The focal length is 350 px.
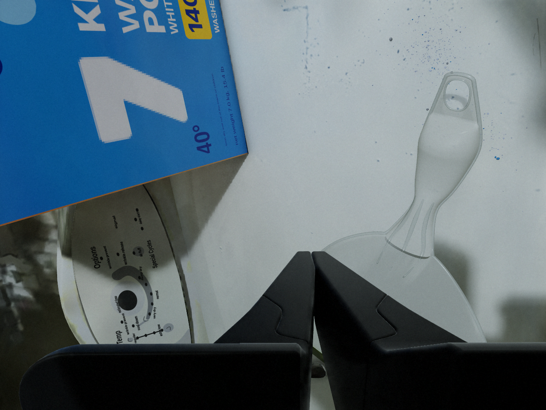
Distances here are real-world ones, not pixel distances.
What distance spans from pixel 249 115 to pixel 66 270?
1.080ft

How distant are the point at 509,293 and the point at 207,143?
0.27 meters

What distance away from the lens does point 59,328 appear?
0.72 m

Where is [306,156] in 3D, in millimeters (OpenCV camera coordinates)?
(31, -44, 319)

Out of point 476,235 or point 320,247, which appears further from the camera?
point 320,247

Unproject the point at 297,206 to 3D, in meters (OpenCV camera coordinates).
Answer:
(0.024, 0.001, 0.344)

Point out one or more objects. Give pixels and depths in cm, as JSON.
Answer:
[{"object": "dustpan", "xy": [445, 304], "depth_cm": 23.1}]

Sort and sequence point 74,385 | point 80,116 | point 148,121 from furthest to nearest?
point 148,121, point 80,116, point 74,385

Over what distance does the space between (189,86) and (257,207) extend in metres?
0.14

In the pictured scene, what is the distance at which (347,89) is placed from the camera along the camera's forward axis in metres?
0.27

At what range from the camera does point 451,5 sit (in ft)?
0.69

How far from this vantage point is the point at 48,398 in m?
0.04

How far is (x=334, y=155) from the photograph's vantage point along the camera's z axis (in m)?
0.30

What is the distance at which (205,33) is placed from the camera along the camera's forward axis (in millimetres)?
327

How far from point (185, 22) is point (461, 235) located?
0.29m

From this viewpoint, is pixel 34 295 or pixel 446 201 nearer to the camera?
pixel 446 201

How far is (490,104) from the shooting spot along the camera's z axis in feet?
0.69

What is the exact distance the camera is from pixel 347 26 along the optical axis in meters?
0.26
